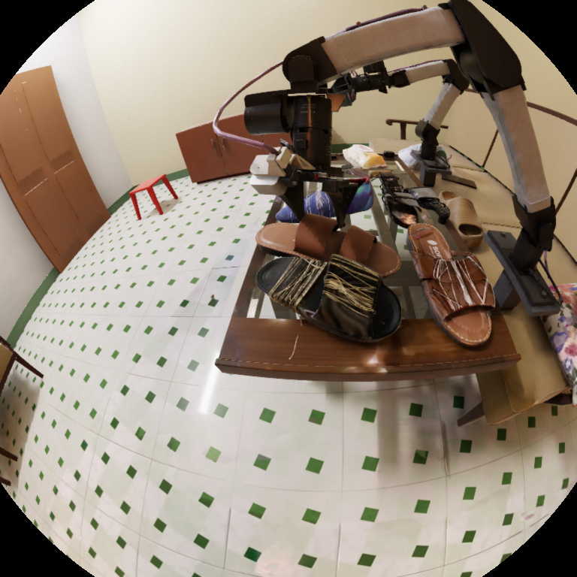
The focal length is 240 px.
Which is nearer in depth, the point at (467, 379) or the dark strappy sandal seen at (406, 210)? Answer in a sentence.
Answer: The dark strappy sandal seen at (406, 210) is the nearer one.
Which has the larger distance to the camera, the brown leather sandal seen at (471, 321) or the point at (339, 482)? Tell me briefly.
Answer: The point at (339, 482), by depth.
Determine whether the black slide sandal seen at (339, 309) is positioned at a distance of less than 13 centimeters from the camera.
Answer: No.
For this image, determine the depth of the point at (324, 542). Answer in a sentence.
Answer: Its depth is about 36.1 centimeters.
